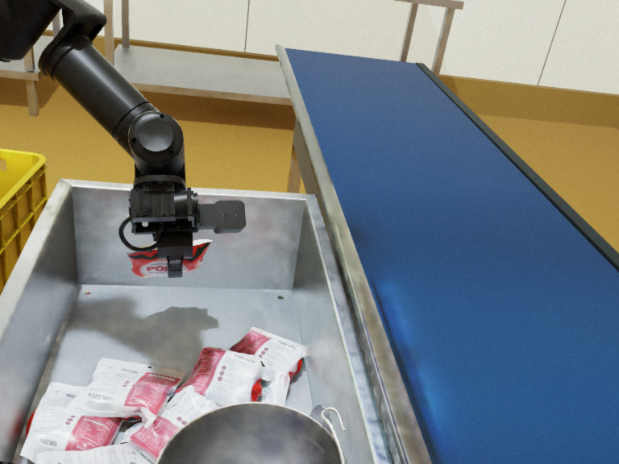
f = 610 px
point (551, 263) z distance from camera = 41.5 inches.
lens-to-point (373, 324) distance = 32.5 inches.
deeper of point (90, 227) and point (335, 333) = Point (90, 227).
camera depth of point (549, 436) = 27.6 inches.
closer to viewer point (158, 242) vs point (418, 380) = Point (418, 380).
